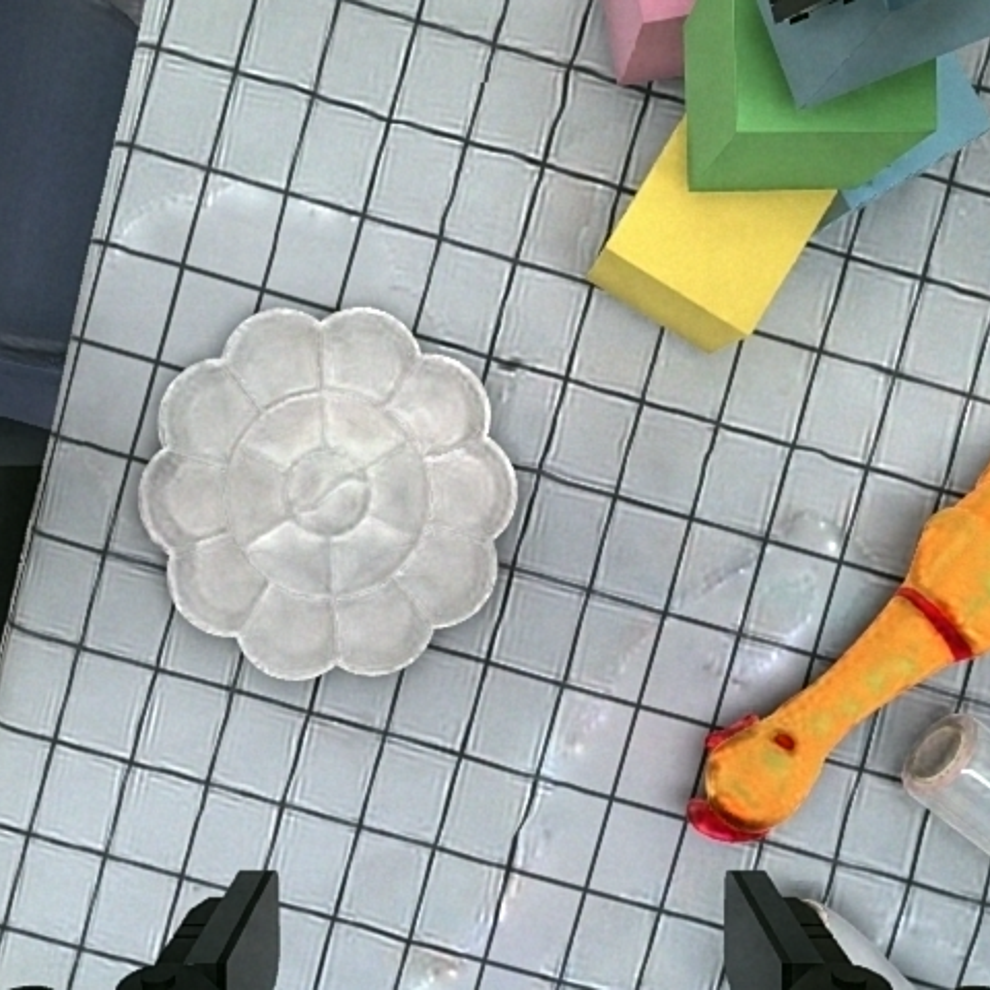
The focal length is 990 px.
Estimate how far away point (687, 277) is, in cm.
40.7
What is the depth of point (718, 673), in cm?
48.5
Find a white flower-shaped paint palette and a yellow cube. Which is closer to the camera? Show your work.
White flower-shaped paint palette: at (254, 487), depth ≈ 46.9 cm
Yellow cube: at (712, 302), depth ≈ 40.8 cm
Comparison: 40.8 < 46.9
Answer: yellow cube
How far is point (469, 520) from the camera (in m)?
0.471
